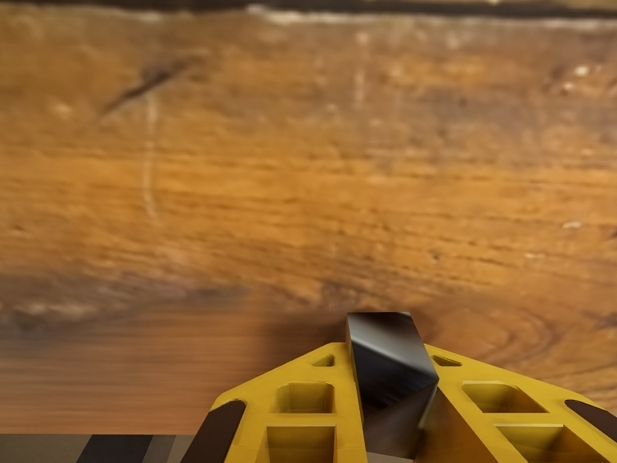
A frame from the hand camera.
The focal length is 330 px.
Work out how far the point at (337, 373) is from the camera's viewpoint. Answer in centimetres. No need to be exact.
~7 cm
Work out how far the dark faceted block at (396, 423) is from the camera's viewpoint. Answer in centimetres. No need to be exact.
~6 cm
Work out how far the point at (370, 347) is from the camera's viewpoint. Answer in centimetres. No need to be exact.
~7 cm
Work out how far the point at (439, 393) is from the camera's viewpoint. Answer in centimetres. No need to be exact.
~6 cm
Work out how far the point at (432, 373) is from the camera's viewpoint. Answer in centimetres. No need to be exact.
~6 cm
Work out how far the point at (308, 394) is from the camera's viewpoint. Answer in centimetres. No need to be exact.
~7 cm
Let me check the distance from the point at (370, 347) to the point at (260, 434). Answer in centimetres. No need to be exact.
~3 cm
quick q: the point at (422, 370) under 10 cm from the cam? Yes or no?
Yes
